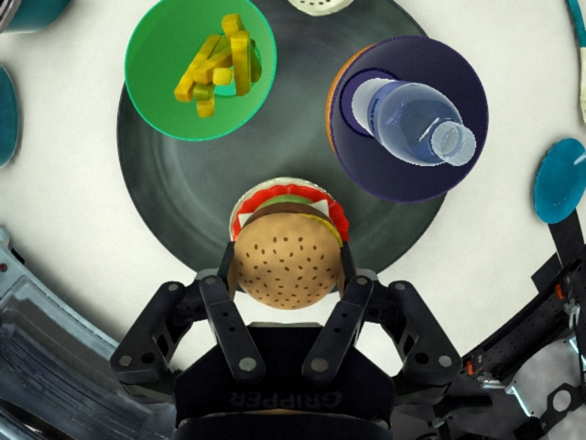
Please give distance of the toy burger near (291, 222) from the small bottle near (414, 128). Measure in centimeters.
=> 8.1 cm.
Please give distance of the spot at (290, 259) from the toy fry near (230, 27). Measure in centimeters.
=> 13.3 cm.
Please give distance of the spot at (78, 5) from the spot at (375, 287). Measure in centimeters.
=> 31.4 cm.
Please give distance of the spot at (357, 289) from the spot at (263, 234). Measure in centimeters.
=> 5.7 cm.
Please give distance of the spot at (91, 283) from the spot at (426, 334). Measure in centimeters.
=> 35.1 cm.
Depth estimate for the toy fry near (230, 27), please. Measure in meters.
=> 0.140 m.
